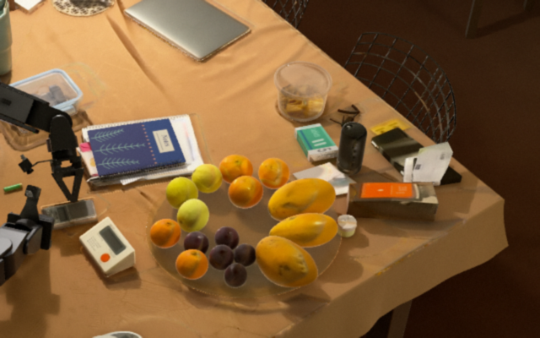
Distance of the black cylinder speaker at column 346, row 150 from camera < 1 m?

nope

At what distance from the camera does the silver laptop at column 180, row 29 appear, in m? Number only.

3.02

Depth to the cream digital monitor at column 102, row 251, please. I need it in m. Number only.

2.39

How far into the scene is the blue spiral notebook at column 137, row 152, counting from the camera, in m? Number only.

2.62

